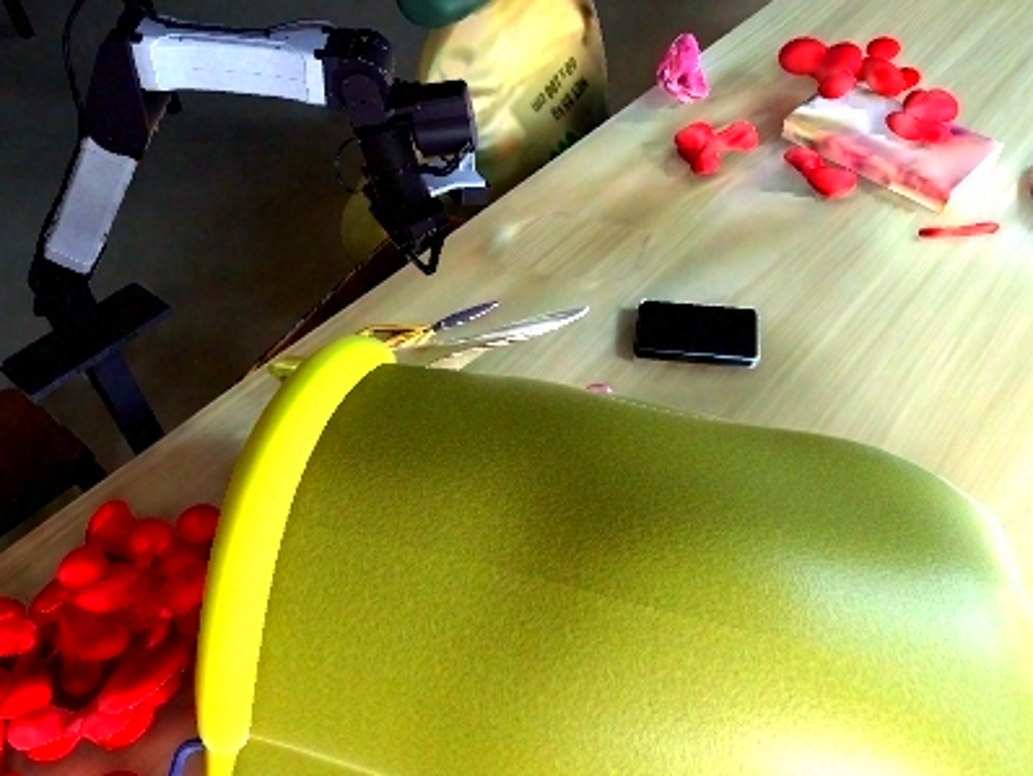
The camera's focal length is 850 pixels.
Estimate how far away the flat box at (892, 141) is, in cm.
137.0
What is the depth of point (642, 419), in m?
0.684
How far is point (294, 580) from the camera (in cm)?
60.5
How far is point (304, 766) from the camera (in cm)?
71.4
